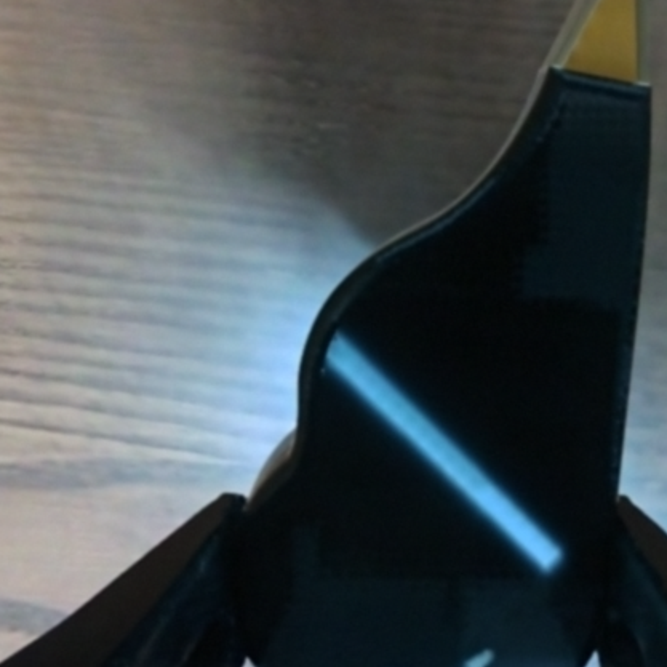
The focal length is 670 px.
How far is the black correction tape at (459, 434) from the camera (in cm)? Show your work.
Physical size: about 3.5 cm
Opposite edges: (315, 318), (634, 352)
Size in the image = sqrt((634 - 315)^2 + (352 - 318)^2) = 321 px
Depth = focal length * physical size / size in the image = 670 * 3.5 / 321 = 7.3 cm
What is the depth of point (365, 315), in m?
0.071
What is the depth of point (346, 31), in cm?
15.1
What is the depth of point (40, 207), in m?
0.164
